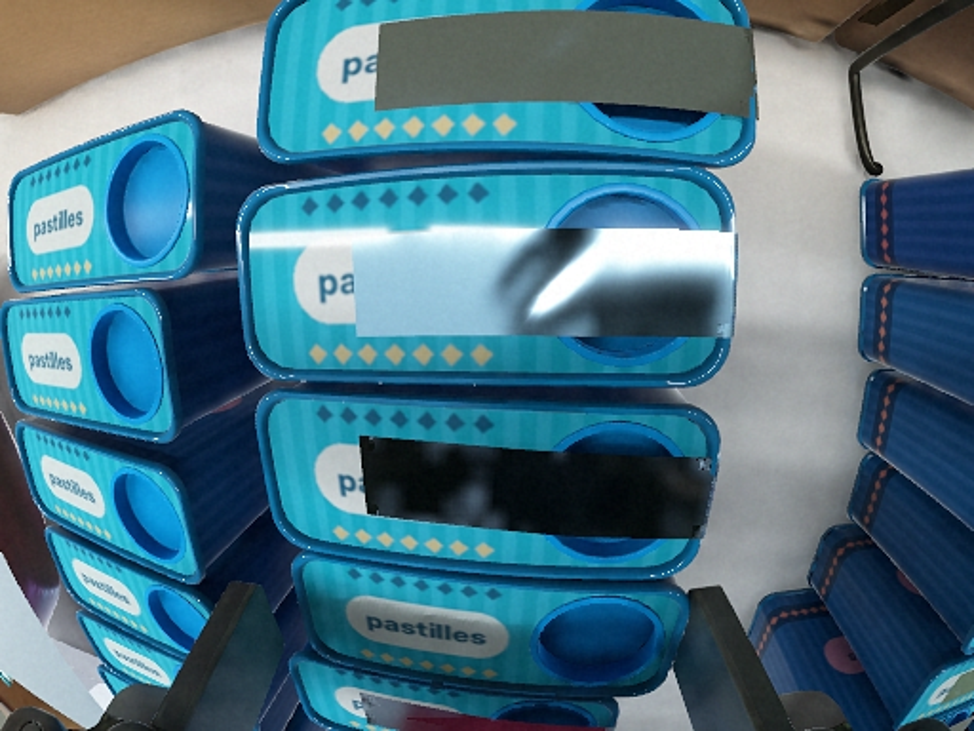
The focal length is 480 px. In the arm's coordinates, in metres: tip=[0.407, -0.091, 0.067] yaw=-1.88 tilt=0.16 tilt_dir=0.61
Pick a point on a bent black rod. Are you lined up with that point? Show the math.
Bent black rod: pixel (898, 39)
Spot straight below the gripper: (508, 449)
Gap right in the picture ≈ 0.128 m
Gap up in the picture ≈ 0.150 m
Picture right, in the arm's axes = (cos(yaw), sin(yaw)) = (cos(-1.88), sin(-1.88)) = (-0.304, -0.953)
Picture up, in the arm's axes = (-sin(yaw), cos(yaw)) = (0.953, -0.304)
Move = gap right · picture right + gap up · picture up = 0.128 · (-0.304, -0.953) + 0.150 · (0.953, -0.304) = (0.104, -0.168) m
Goal = tip + move = (0.407, -0.091) + (0.104, -0.168) = (0.511, -0.259) m
Distance to move = √(0.104² + (-0.168)²) = 0.198 m
Lined up (within 0.02 m)? 0.198 ≥ 0.02, so no
